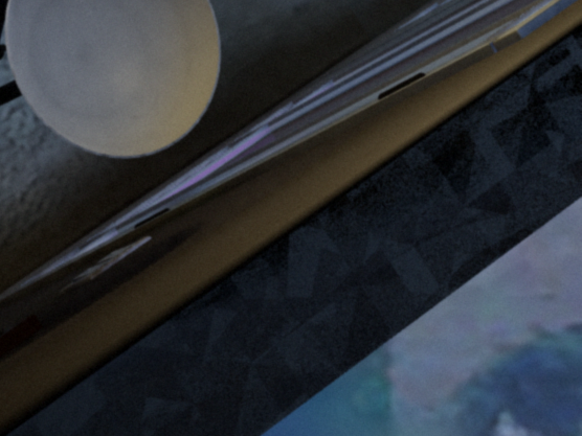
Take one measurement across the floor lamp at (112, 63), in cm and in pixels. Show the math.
True size ≈ 27.1 cm
Edges: (6, 9), (205, 111)
Size in the image = √((205 - 6)² + (111 - 9)²) = 224 px
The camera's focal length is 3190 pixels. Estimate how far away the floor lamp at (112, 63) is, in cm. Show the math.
Distance from the camera = focal length × true size / size in the image = 3190 × 27.1 / 224 = 385.9 cm
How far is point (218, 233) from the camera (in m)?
3.700
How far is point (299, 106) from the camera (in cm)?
540.5
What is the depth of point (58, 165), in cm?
575.5
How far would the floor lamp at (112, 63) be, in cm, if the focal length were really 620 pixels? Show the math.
Distance from the camera = focal length × true size / size in the image = 620 × 27.1 / 224 = 75.0 cm
